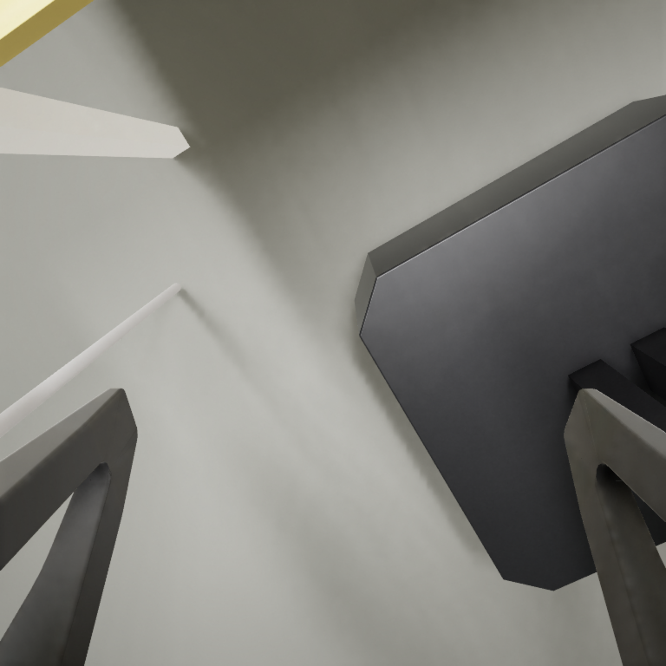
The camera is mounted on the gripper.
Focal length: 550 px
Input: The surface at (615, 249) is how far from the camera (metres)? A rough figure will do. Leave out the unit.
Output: 0.73
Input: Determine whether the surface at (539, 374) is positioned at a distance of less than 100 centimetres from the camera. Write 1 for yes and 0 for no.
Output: 1
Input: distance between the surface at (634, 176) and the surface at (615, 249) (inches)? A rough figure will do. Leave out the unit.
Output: 4
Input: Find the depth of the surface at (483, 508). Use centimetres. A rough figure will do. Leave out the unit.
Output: 85
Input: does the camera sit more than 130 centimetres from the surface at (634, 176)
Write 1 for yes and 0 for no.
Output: 0
